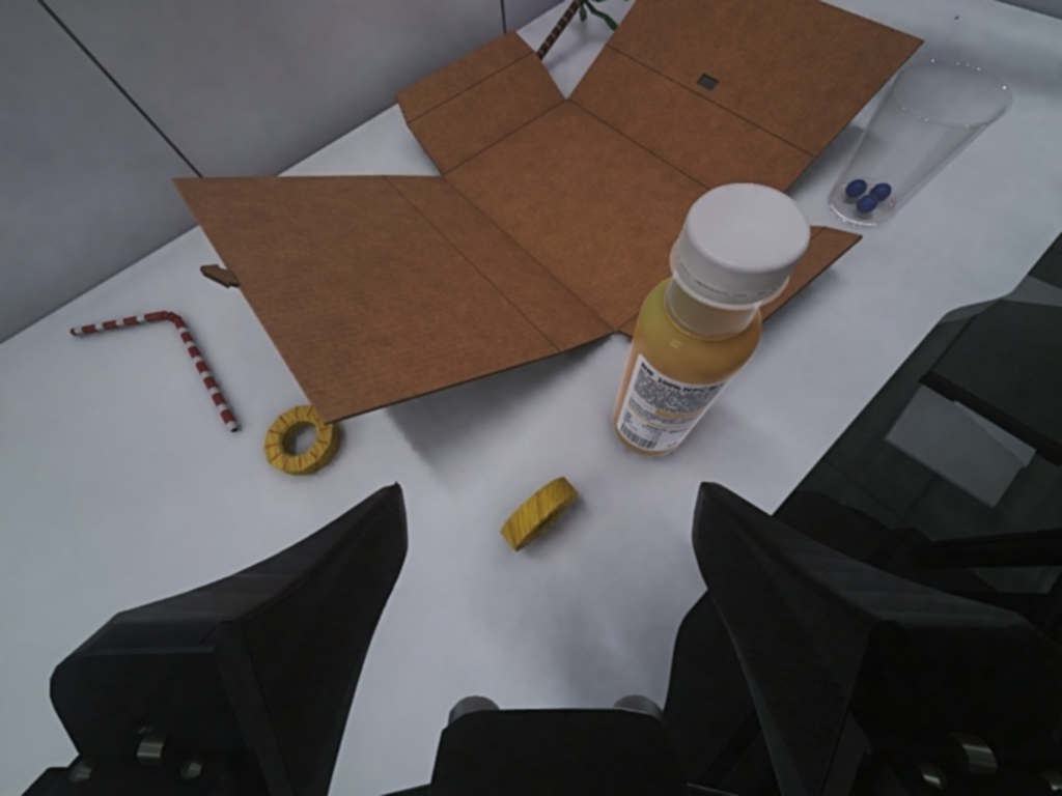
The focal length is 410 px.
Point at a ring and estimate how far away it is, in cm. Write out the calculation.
Pixel: (324, 452)
Endpoints: (272, 423), (330, 460)
Size in the image = √((330 − 272)² + (460 − 423)²) = 69 px
Real size ≈ 5.4 cm
Depth = focal length × real size ÷ size in the image = 410 × 5.4 ÷ 69 = 32.1 cm
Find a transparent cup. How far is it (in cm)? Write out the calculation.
Pixel: (942, 104)
Endpoints: (878, 104), (940, 171)
Size in the image = √((940 − 878)² + (171 − 104)²) = 91 px
Real size ≈ 6.8 cm
Depth = focal length × real size ÷ size in the image = 410 × 6.8 ÷ 91 = 30.6 cm
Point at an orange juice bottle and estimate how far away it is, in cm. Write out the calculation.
Pixel: (680, 390)
Endpoints: (635, 328), (734, 376)
Size in the image = √((734 − 635)² + (376 − 328)²) = 110 px
Real size ≈ 4.8 cm
Depth = focal length × real size ÷ size in the image = 410 × 4.8 ÷ 110 = 17.9 cm
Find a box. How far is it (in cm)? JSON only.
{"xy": [621, 186], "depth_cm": 39.9}
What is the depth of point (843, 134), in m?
0.406
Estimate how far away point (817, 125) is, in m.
0.349
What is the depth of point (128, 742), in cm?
5.7
